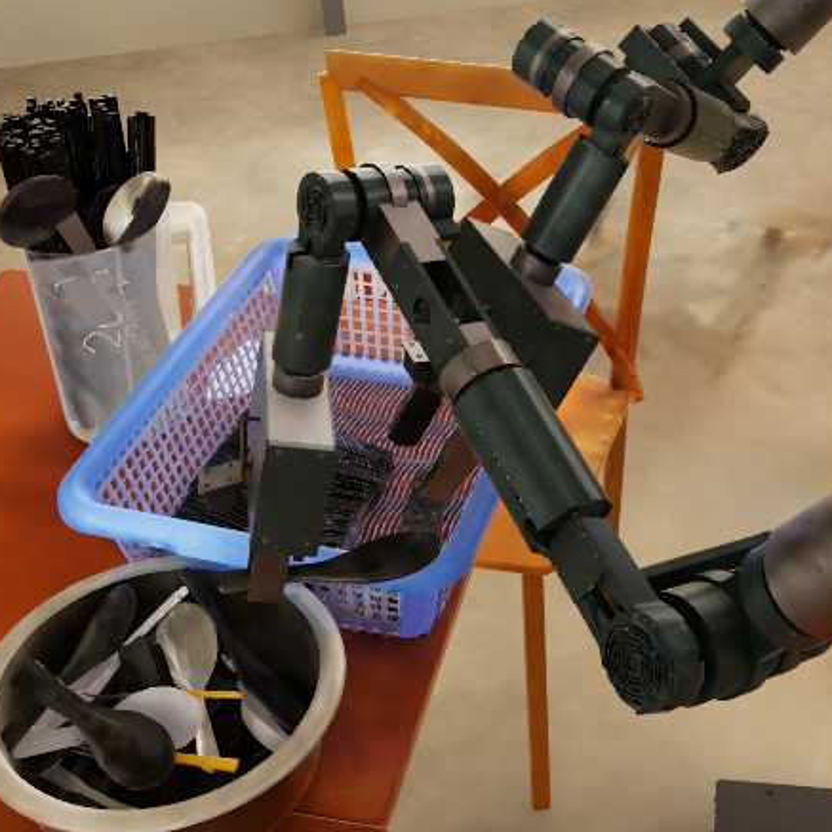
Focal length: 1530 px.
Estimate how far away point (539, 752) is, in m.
2.02
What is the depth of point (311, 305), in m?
0.96
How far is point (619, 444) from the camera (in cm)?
214.4
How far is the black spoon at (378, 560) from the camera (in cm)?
107.7
